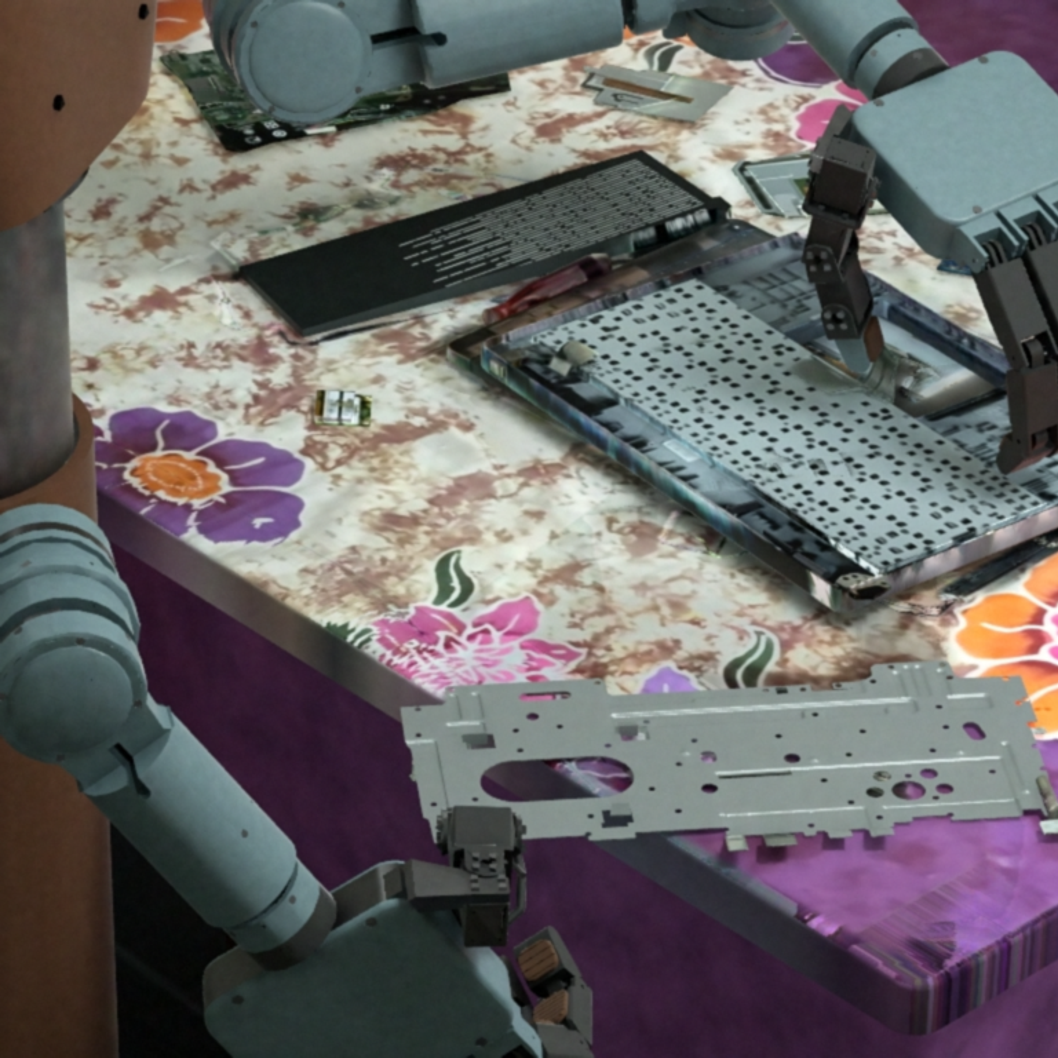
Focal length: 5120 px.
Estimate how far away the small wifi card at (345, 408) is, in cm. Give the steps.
True size ≈ 2.9 cm
Edges: (315, 407), (370, 409)
Size in pixels = √((370 - 315)² + (409 - 407)²) = 55 px
Depth = focal length × true size / size in pixels = 5120 × 2.9 / 55 = 270.0 cm
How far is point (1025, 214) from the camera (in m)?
2.530
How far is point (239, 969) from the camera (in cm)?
213.3
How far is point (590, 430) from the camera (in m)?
2.631
